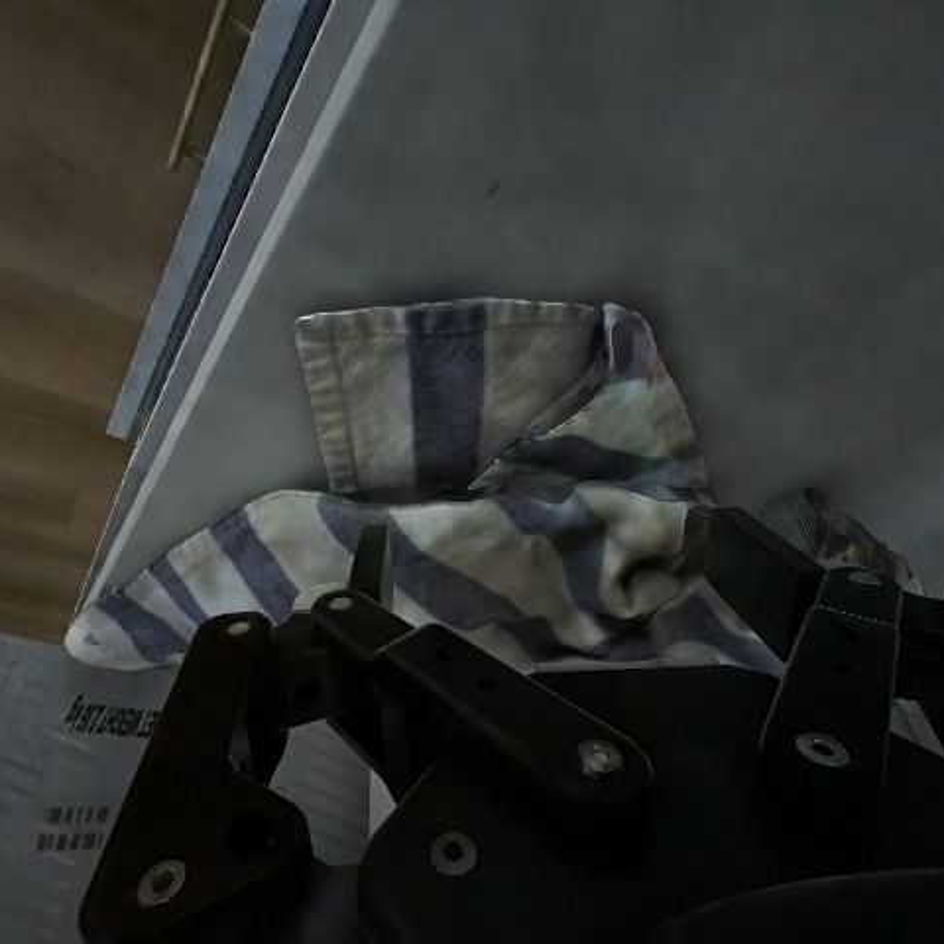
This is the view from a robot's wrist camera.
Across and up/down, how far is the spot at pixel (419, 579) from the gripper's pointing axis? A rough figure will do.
left by 0.03 m / down by 0.03 m

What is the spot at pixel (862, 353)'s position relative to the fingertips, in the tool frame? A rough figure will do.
right by 0.09 m / up by 0.05 m / forward by 0.01 m

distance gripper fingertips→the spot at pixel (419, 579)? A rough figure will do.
0.05 m

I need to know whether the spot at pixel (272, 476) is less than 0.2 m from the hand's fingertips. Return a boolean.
true

